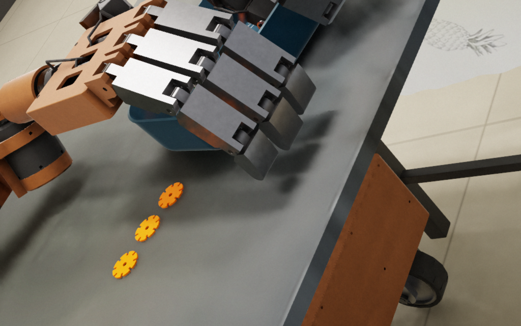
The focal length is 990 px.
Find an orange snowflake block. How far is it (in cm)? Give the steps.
Position in the image: (170, 199)
Endpoints: (160, 206), (181, 183)
Apparent span = sqrt((181 - 160)^2 + (206 - 183)^2) = 31 px
True span ≈ 3.2 cm
Distance = focal length * true span / apparent span = 990 * 3.2 / 31 = 102.2 cm
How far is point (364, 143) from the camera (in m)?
0.861
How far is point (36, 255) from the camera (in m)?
1.118
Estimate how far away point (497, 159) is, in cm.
163.1
